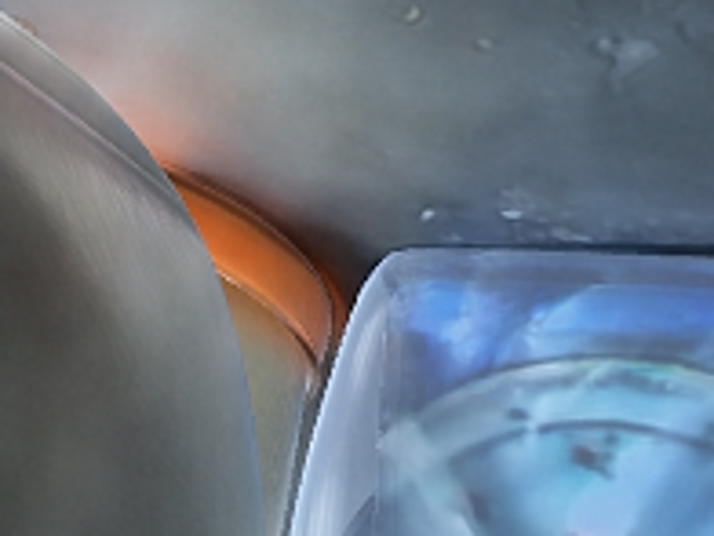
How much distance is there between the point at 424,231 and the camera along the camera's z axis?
0.839ft

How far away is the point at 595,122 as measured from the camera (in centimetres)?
21.3

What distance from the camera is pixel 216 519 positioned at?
0.257 ft

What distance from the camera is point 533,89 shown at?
0.209 metres

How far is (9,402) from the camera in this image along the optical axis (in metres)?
0.061

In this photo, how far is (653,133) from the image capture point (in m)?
0.212

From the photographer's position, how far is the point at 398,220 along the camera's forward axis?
0.834ft

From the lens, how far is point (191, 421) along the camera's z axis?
7.9 centimetres
